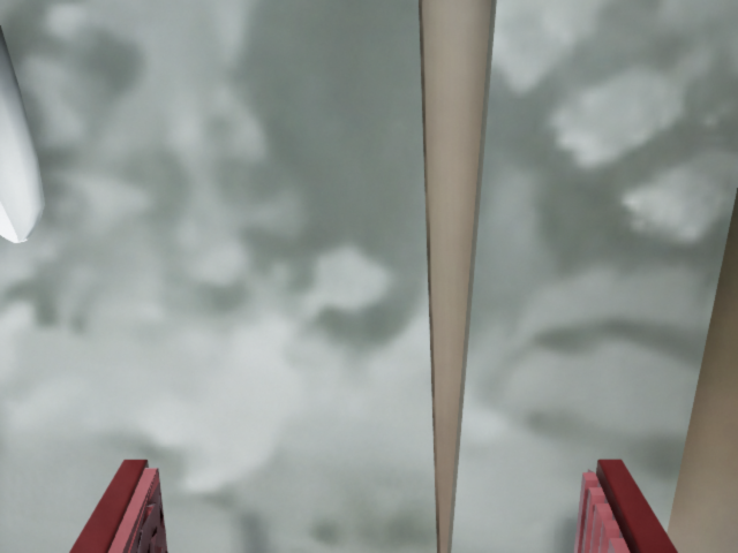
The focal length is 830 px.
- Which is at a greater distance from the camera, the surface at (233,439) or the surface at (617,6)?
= surface at (233,439)
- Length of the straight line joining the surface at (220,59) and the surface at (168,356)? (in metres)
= 0.064
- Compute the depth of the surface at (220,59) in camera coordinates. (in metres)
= 0.155
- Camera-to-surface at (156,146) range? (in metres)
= 0.161
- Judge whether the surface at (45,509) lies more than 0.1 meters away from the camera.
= Yes
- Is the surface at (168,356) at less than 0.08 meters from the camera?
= No
